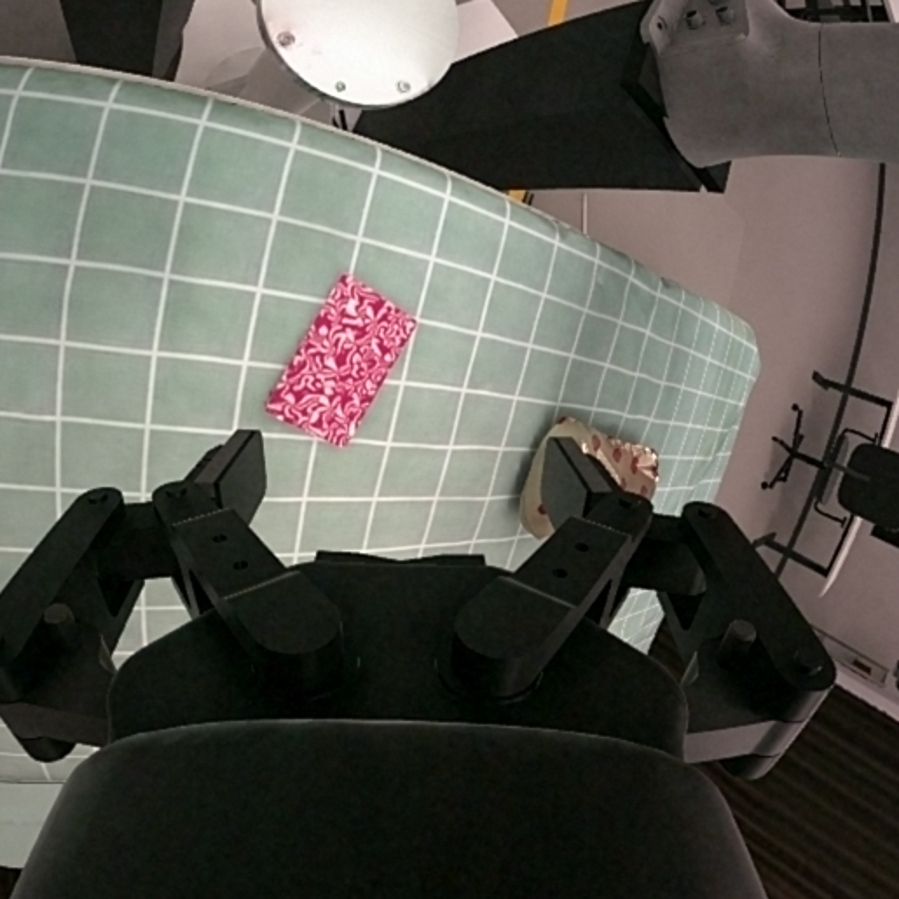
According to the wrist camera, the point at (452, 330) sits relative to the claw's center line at 0.8 cm up.
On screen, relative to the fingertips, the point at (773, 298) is higher.
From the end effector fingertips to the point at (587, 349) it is 27.1 cm.
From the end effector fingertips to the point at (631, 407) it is 34.6 cm.
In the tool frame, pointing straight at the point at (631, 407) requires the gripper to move down.
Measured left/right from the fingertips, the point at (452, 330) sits 2.8 cm right.
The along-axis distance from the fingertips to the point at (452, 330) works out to 16.6 cm.
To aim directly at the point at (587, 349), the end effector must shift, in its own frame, down.
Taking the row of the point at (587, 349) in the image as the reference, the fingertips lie below it.
